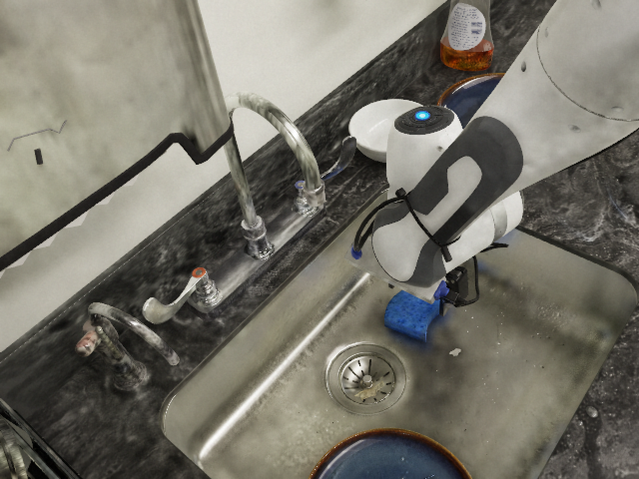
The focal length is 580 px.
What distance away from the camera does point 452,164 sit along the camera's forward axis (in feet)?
1.65

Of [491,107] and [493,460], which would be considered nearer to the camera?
[491,107]

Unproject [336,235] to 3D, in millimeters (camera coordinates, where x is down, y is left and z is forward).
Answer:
(-7, -26, 881)

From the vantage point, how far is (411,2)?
3.369 feet

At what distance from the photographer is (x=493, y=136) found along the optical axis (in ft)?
1.51

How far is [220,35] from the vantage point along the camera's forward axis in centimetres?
72.2

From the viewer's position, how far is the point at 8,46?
0.33m

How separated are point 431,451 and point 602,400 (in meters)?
0.22

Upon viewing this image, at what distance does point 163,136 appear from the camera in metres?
0.45

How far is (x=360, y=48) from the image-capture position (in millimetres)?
965

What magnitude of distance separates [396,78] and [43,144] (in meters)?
0.80

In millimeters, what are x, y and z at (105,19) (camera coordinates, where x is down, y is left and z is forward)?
(-141, 137, 375)

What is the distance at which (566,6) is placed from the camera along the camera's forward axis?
39.6cm

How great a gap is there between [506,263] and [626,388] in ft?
0.97

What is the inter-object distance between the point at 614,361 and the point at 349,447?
343 mm

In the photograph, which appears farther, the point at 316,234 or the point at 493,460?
the point at 316,234

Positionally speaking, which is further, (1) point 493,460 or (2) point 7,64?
(1) point 493,460
